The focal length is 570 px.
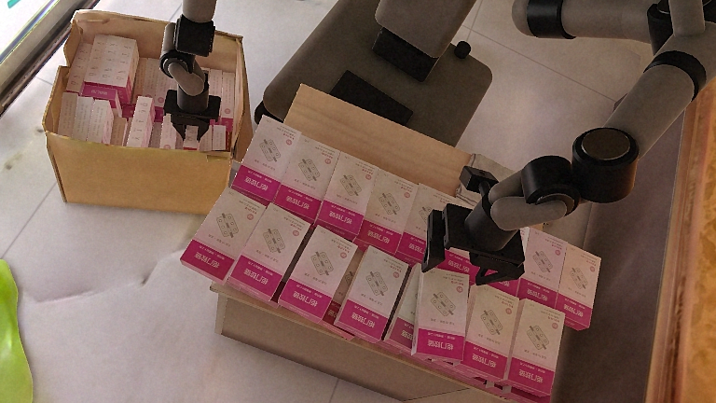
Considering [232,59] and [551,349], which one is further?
[232,59]

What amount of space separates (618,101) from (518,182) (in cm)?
142.2

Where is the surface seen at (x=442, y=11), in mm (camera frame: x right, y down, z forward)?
(163, -367, 1100)

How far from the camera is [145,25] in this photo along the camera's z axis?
121.6 centimetres

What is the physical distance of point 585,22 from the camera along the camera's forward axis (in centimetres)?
84.6

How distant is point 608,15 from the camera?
809mm

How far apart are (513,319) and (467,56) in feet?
3.021

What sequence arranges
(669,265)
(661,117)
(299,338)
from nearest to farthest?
(661,117) < (299,338) < (669,265)

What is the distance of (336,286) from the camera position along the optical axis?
0.797m

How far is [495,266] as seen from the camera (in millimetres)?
700

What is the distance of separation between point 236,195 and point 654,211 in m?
1.056

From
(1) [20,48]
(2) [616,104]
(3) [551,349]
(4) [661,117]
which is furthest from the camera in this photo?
(2) [616,104]

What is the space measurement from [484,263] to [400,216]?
7.90 inches

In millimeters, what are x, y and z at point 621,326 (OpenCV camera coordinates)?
(600, 283, 1295)

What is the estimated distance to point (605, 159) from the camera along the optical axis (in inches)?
22.50

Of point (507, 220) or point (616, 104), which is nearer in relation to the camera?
point (507, 220)

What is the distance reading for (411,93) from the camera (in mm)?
1446

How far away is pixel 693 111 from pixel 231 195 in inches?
48.81

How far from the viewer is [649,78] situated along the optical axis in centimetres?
63.7

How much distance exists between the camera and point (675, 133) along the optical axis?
4.753 ft

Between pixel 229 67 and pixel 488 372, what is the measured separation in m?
0.914

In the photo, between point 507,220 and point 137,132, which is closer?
point 507,220

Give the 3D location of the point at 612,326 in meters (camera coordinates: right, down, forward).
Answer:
(0.594, 0.292, 1.324)
